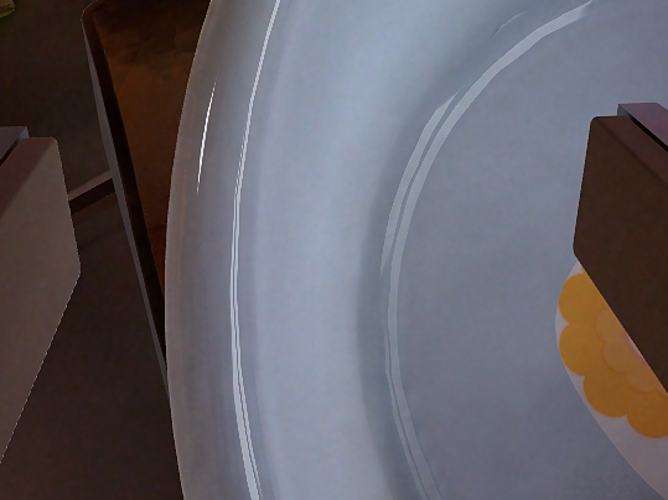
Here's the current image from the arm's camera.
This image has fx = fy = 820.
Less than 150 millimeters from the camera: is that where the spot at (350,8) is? no
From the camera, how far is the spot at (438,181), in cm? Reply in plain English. From the lens, the spot at (438,181) is about 27.5 centimeters away.
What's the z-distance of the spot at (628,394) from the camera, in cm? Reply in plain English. The distance between the lens and the spot at (628,394) is 26.8 centimeters.
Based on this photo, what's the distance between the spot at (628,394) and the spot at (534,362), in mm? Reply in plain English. The straight-line distance between the spot at (628,394) and the spot at (534,362) is 32 millimeters.
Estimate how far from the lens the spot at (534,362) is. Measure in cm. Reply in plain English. The depth of the spot at (534,362) is 26.7 centimeters.
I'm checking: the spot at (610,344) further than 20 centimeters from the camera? yes
